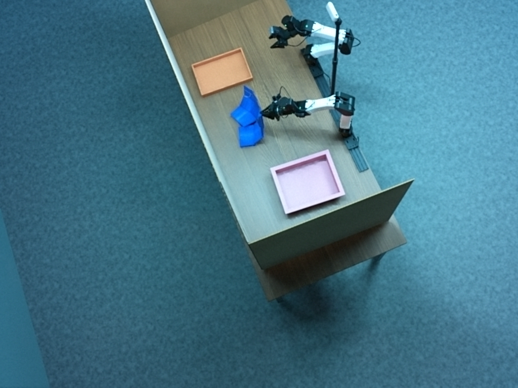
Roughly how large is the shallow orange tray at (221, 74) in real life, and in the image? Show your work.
Physical size: about 32.9 cm
Edge pixels: (197, 81), (247, 63)
Size in the image = sqrt((247 - 197)^2 + (81 - 63)^2) = 53 px
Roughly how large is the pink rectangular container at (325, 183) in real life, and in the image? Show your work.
Physical size: about 35.0 cm
Edge pixels: (278, 191), (336, 171)
Size in the image = sqrt((336 - 278)^2 + (191 - 171)^2) = 61 px
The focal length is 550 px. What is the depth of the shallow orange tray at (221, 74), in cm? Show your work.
Distance = focal length * physical size / size in the image = 550 * 32.9 / 53 = 341.4 cm
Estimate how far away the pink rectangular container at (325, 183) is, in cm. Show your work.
Distance = focal length * physical size / size in the image = 550 * 35.0 / 61 = 315.6 cm
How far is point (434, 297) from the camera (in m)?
3.698
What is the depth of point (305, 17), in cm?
436.0
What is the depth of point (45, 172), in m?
4.180
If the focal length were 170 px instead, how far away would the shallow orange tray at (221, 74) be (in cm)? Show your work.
Distance = focal length * physical size / size in the image = 170 * 32.9 / 53 = 105.5 cm
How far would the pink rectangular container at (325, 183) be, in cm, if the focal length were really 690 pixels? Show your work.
Distance = focal length * physical size / size in the image = 690 * 35.0 / 61 = 395.9 cm
